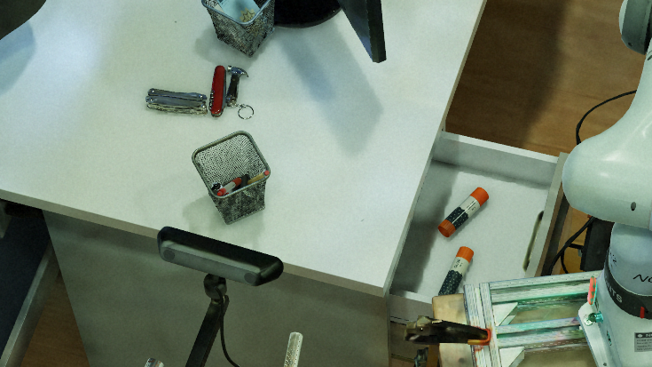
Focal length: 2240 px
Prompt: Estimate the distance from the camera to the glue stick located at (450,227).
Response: roughly 3.7 m

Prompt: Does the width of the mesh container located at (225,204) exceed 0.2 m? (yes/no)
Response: no

